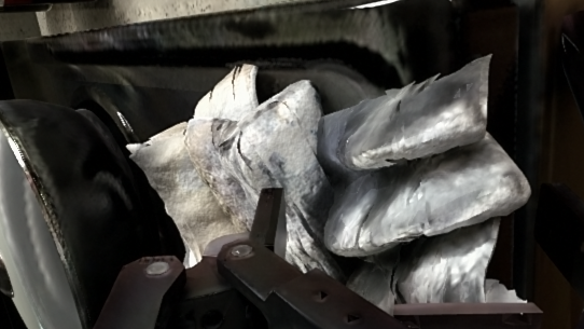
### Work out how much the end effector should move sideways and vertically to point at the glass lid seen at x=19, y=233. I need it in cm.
left by 24.6, down by 9.5

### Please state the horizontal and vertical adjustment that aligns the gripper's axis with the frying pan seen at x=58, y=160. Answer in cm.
left by 21.6, down by 4.5

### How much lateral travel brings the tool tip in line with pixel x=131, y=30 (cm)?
left by 15.6

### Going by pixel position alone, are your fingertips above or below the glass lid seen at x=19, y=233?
above

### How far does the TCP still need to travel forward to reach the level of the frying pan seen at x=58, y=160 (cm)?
15.6

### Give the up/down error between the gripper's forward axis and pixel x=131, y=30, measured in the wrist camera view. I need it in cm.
up by 4.1

